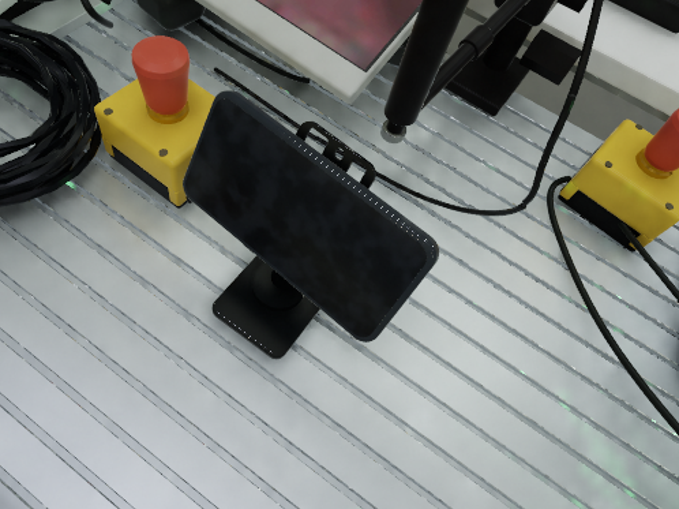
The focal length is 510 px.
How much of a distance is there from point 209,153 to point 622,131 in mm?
323

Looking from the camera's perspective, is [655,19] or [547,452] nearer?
[547,452]

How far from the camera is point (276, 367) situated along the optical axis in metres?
0.323

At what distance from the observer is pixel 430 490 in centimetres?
30.5

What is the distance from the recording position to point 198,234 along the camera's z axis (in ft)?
1.195

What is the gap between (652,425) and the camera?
35.8 cm

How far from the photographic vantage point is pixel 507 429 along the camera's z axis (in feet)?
1.092

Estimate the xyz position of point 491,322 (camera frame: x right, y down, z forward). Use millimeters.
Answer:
(107, 48, 369)

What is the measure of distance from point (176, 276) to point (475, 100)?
1.010 ft

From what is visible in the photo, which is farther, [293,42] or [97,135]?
[293,42]

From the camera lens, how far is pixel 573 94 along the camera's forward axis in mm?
225

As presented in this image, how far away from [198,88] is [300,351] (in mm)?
197

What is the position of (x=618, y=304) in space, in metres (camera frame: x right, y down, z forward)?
(0.209, 0.038, 0.396)

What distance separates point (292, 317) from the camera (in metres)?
0.334

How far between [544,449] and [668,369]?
0.121 m

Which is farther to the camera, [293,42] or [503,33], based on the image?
[503,33]

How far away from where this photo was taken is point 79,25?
43.5cm
